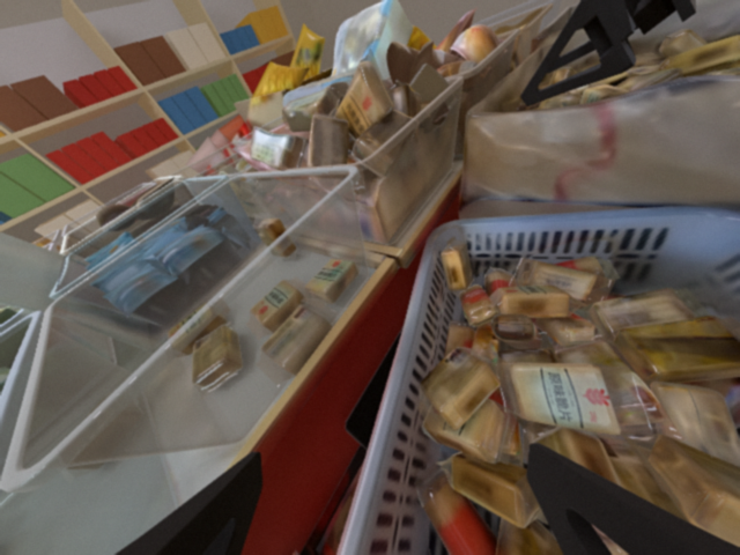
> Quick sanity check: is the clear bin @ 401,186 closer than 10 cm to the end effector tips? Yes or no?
No
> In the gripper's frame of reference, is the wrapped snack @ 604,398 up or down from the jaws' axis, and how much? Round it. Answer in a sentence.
In the end effector's frame, the vertical correction needed to align with the wrapped snack @ 604,398 is 4 cm down.
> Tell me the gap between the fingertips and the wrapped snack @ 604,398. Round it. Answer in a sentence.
From the end effector fingertips to the wrapped snack @ 604,398 it is 20 cm.
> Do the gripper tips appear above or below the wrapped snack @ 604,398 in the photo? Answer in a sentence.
In the photo, the gripper tips are below the wrapped snack @ 604,398.
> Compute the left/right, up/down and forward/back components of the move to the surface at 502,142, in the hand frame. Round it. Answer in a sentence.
Reaching the surface at 502,142 means the fingers travel 18 cm to the right, 22 cm up and 27 cm forward.
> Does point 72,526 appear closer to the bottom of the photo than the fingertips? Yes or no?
Yes.
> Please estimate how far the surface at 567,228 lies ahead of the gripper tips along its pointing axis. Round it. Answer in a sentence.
To be level with the surface at 567,228, the gripper must still advance 24 cm.
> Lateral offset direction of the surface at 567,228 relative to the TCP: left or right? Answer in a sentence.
Measured against the claw, the surface at 567,228 lies right.
